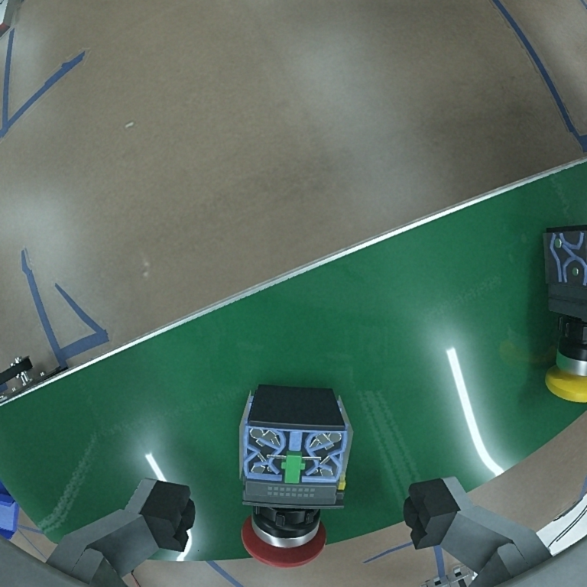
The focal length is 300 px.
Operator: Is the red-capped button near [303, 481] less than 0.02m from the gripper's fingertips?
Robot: yes
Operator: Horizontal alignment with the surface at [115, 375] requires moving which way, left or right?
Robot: Left for the surface at [115, 375].
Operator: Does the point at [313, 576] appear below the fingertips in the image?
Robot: Yes.
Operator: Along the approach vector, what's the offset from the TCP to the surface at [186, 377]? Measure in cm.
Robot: Around 4.3cm to go.
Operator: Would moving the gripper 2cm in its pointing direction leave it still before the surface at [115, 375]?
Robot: yes
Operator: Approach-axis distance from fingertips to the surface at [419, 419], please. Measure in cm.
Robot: 4.3cm more.
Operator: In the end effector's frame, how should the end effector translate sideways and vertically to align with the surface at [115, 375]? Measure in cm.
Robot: You'd move 8.3cm to the left and 2.1cm up.
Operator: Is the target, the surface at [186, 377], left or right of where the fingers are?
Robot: Left!
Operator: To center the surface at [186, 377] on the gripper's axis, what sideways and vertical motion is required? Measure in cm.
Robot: Move 4.7cm to the left and 2.4cm up.
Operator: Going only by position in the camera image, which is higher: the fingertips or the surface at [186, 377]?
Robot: In the camera image, the surface at [186, 377] appears higher than the fingertips.
